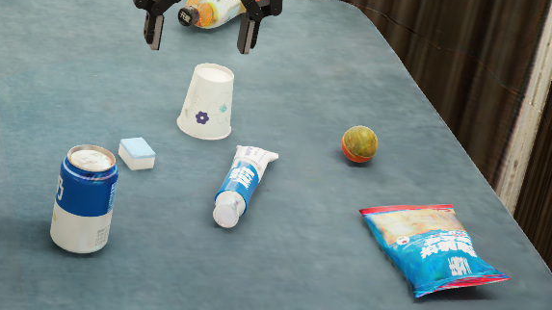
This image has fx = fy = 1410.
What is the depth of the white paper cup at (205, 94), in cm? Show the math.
Real size ≈ 10.3 cm
Edge pixels: (203, 139), (207, 63)
Size in the image = √((207 − 203)² + (139 − 63)²) = 76 px
Distance = focal length × real size / size in the image = 1410 × 10.3 / 76 = 191.1 cm
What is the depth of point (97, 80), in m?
1.988
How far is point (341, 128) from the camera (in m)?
1.983
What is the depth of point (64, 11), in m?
2.175
